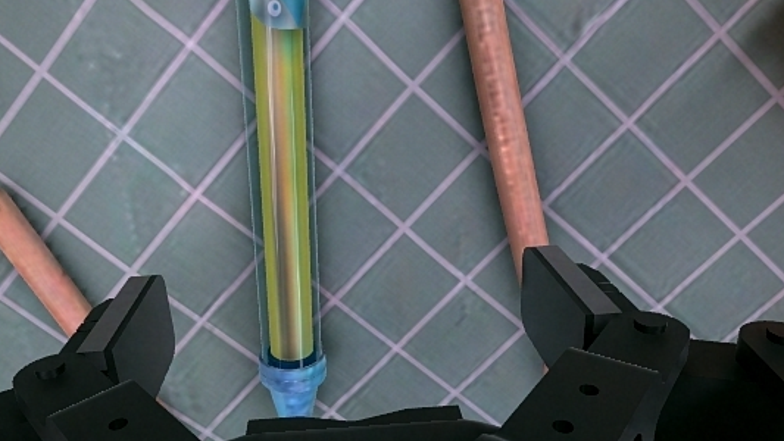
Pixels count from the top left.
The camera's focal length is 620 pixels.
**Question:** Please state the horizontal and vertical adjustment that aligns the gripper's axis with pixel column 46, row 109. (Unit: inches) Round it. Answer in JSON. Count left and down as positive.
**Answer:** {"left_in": 5, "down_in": -1}

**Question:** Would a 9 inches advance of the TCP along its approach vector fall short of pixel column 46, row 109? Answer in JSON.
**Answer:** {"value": false}

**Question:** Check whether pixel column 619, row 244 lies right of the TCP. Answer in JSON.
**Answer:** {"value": true}

